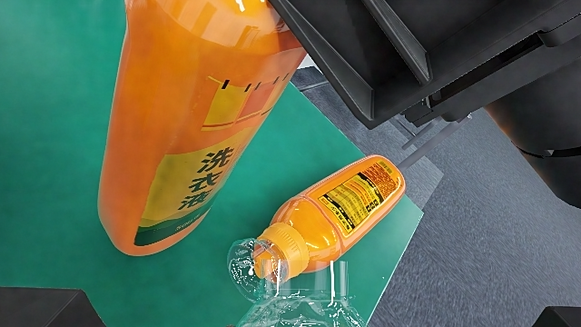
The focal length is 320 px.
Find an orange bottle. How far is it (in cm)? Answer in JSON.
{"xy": [310, 223], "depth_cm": 31.8}
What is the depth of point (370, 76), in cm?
11.4
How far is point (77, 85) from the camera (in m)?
0.370
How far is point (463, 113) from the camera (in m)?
0.113
